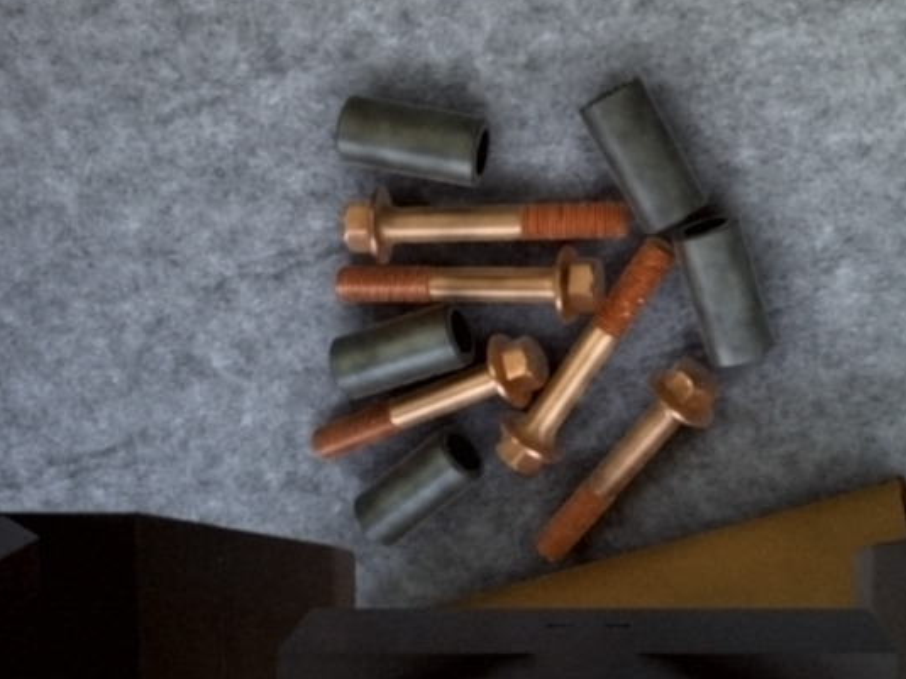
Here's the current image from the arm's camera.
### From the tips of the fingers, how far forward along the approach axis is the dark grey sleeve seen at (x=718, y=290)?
9.0 centimeters

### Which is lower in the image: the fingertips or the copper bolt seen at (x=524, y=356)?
the fingertips

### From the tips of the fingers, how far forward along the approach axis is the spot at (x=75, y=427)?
14.5 centimeters

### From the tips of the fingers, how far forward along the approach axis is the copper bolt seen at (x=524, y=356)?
10.3 centimeters

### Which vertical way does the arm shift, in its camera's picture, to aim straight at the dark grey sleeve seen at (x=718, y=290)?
up

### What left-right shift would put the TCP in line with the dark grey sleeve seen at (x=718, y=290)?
2.8 centimeters to the right

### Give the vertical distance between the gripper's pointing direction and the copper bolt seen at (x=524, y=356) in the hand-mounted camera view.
2.5 centimeters up

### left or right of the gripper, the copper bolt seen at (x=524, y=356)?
left

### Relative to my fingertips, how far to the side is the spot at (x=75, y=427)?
16.3 centimeters to the left

